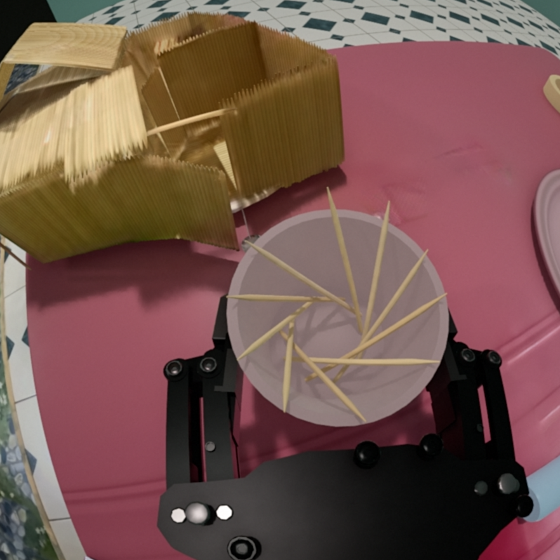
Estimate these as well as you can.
* **the toothpick at pixel (302, 278) depth (from camera) (mm):** 108
* **the stick house model at pixel (100, 105) depth value (mm):** 120
* **the spot at pixel (258, 277) vs the spot at pixel (471, 357) closest:** spot at pixel (471, 357)
* **the spot at pixel (290, 167) depth estimate (mm):** 170
* **the spot at pixel (405, 352) depth value (mm):** 107
* **the spot at pixel (69, 124) camera distance (mm):** 117
